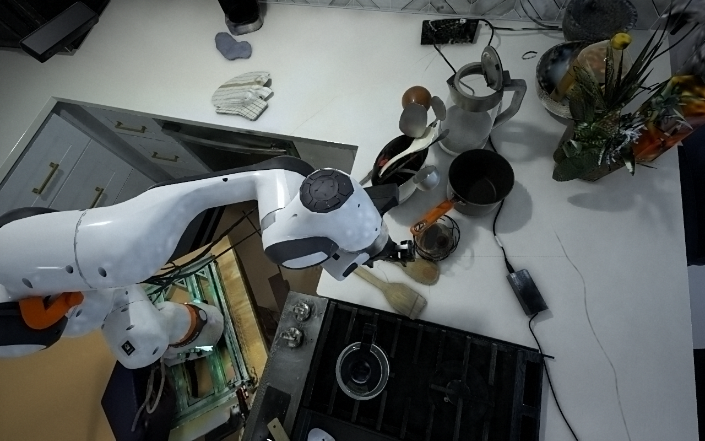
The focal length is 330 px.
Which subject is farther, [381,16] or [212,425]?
[381,16]

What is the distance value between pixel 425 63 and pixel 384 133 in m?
0.330

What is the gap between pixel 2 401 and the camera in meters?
1.120

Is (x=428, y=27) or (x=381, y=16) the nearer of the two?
(x=428, y=27)

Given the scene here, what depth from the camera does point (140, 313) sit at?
0.737m

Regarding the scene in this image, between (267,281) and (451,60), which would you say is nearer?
(451,60)

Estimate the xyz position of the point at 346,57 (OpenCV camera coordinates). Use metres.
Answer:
(-0.022, -0.620, 1.238)

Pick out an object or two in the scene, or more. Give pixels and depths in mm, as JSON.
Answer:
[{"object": "glass kettle", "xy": [471, 109], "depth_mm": 842}, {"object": "steel ladle", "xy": [427, 181], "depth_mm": 765}, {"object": "small saucepan", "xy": [476, 167], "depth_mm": 976}, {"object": "potted plant", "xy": [587, 155], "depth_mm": 802}]

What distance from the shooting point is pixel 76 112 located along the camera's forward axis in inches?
59.03

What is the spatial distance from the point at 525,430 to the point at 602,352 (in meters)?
0.268

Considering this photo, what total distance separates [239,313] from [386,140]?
0.778m

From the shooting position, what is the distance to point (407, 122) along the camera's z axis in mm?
873

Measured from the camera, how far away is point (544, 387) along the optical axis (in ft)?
2.558

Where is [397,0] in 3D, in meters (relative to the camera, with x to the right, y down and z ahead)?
(0.173, -0.845, 1.254)

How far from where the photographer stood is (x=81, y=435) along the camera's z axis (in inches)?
41.22

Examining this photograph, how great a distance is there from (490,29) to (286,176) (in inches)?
44.37

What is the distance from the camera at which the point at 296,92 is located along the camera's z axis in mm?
1205

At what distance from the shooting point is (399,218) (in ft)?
3.212
